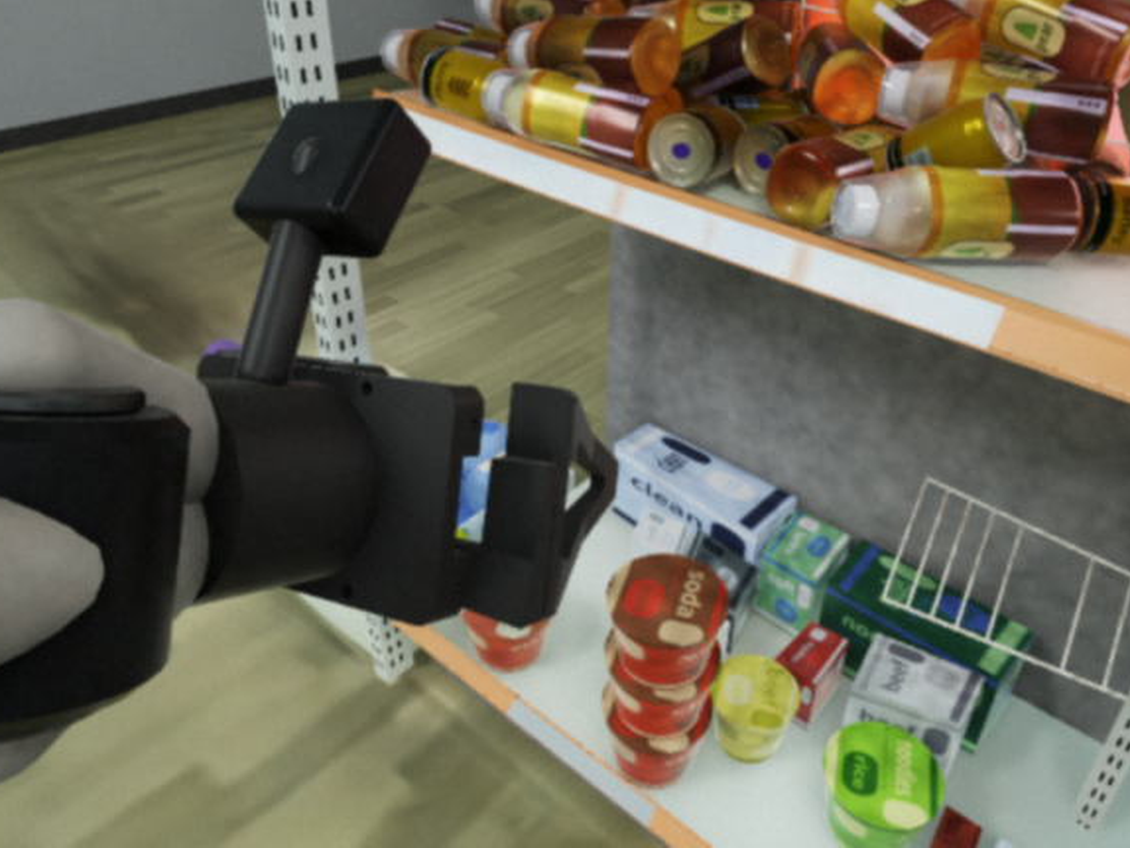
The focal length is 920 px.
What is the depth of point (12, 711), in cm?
14.4
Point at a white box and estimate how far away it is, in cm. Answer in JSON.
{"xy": [904, 681], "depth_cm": 117.2}
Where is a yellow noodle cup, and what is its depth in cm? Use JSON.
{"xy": [749, 687], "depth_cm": 122.0}
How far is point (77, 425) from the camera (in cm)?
14.9
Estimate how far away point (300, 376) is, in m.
0.267
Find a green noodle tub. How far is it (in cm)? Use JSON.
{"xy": [880, 805], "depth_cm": 107.3}
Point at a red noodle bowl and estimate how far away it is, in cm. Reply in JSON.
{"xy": [686, 616], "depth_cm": 104.3}
